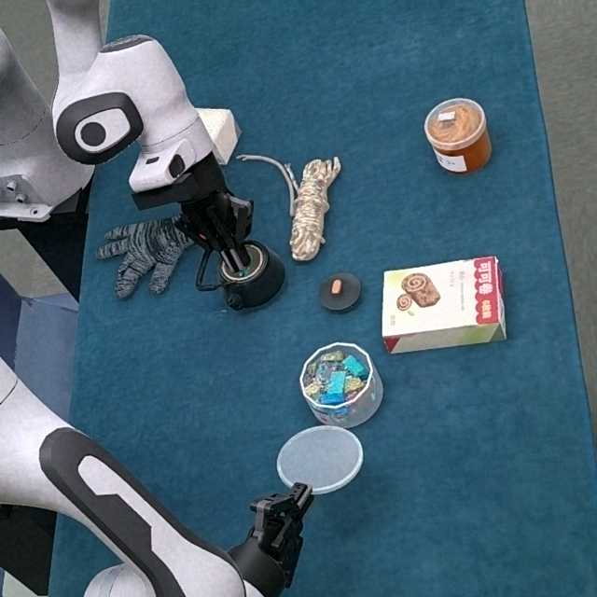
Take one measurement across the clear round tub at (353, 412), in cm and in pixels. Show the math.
Actual size ≈ 11.0 cm
Opposite edges: (322, 347), (360, 423)
Size in pixels = √((360 - 322)² + (423 - 347)²) = 85 px
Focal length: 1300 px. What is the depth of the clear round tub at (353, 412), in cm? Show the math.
Depth = focal length × actual size / size in pixels = 1300 × 11.0 / 85 = 168.2 cm
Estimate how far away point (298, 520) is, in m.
1.476
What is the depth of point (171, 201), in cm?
168.1
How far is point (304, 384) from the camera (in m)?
1.676
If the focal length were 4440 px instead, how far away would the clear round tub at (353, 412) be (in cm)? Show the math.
Depth = focal length × actual size / size in pixels = 4440 × 11.0 / 85 = 574.6 cm
